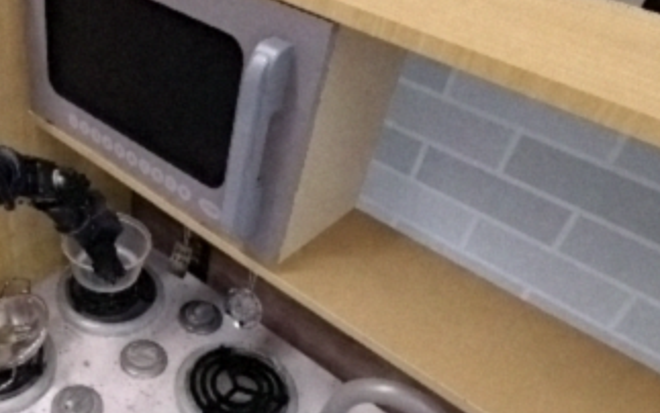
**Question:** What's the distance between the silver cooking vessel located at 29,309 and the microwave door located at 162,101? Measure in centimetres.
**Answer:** 30.7

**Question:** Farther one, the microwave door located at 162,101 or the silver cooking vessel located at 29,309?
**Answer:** silver cooking vessel

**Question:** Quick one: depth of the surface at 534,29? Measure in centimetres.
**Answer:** 39.0

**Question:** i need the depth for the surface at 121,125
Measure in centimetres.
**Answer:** 53.7

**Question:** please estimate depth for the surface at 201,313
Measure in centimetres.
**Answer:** 73.7

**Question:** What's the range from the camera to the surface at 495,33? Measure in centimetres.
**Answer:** 37.4

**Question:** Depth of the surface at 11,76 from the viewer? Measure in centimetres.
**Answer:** 55.8

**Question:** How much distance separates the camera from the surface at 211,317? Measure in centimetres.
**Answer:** 74.2

